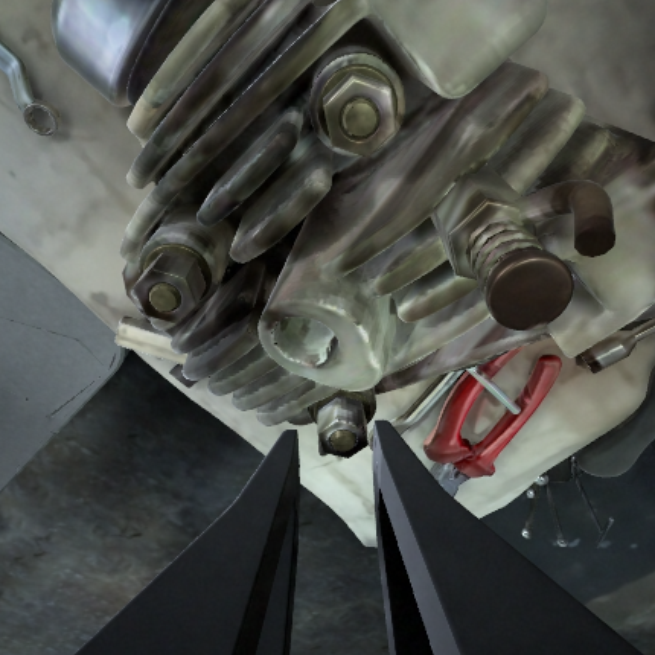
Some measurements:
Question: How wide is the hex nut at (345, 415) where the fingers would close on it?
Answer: 1.1 cm

